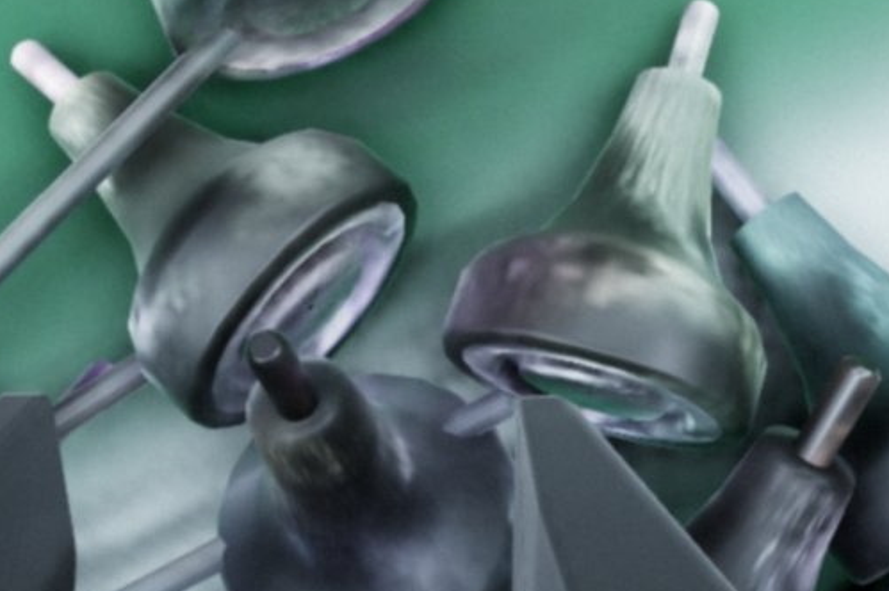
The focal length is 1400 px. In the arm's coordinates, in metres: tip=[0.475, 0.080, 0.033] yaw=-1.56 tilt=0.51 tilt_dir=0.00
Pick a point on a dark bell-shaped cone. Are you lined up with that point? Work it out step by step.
Dark bell-shaped cone: at (358, 561)
Going straight down, the gripper lands at: (309, 438)
Offset right in the image ≈ 0.003 m
Offset up in the image ≈ -0.011 m
Image right, in the arm's axes = (cos(yaw), sin(yaw)) = (cos(-1.56), sin(-1.56)) = (0.011, -1.000)
Image up, in the arm's axes = (-sin(yaw), cos(yaw)) = (1.000, 0.011)
Move = offset right × image right + offset up × image up = 0.003 × (0.011, -1.000) + (-0.011) × (1.000, 0.011) = (-0.011, -0.003) m
Goal = tip + move = (0.475, 0.080) + (-0.011, -0.003) = (0.464, 0.077) m
Distance to move = √((-0.011)² + (-0.003)²) = 0.011 m
Lined up (within 0.02 m)? 0.011 < 0.02, so yes
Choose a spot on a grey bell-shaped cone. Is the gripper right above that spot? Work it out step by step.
Grey bell-shaped cone: at (526, 312)
Going straight down, the gripper lands at: (309, 438)
Offset right in the image ≈ 0.016 m
Offset up in the image ≈ 0.008 m
Image right, in the arm's axes = (cos(yaw), sin(yaw)) = (cos(-1.56), sin(-1.56)) = (0.011, -1.000)
Image up, in the arm's axes = (-sin(yaw), cos(yaw)) = (1.000, 0.011)
Move = offset right × image right + offset up × image up = 0.016 × (0.011, -1.000) + 0.008 × (1.000, 0.011) = (0.008, -0.016) m
Goal = tip + move = (0.475, 0.080) + (0.008, -0.016) = (0.483, 0.064) m
Distance to move = √(0.008² + (-0.016)²) = 0.018 m
Lined up (within 0.02 m)? 0.018 < 0.02, so yes
